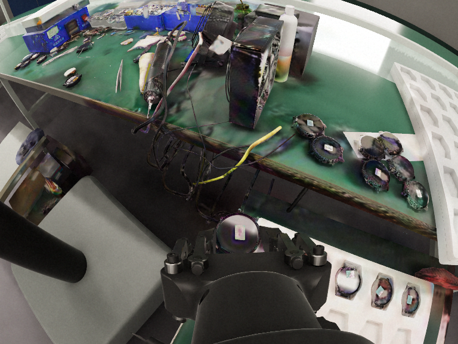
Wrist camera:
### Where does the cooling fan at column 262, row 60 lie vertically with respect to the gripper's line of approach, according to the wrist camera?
up by 179 millimetres

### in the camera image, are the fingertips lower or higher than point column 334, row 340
higher

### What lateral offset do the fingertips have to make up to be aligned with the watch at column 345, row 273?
right by 164 millimetres

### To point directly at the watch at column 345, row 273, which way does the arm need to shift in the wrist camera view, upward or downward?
down

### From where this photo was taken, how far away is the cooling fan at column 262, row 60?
approx. 230 millimetres

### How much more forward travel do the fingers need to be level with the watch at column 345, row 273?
approx. 55 millimetres

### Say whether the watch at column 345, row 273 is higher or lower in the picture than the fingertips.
lower

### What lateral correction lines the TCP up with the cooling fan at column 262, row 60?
right by 27 millimetres

